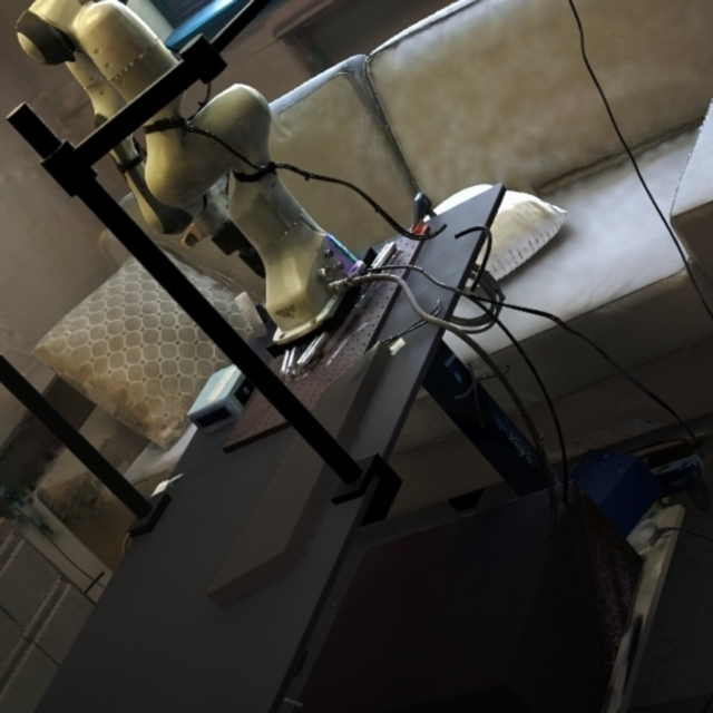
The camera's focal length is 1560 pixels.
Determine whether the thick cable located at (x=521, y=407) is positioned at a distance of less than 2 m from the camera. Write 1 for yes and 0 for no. 0
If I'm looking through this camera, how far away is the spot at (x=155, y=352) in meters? 3.95 m
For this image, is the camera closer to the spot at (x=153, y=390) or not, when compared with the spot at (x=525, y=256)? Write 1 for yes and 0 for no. 0
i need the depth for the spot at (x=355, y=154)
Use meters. 3.84 m
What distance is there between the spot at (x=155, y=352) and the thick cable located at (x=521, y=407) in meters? 1.64 m
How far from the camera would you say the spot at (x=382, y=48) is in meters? 3.74 m
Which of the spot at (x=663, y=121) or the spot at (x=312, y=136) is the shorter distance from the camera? the spot at (x=663, y=121)
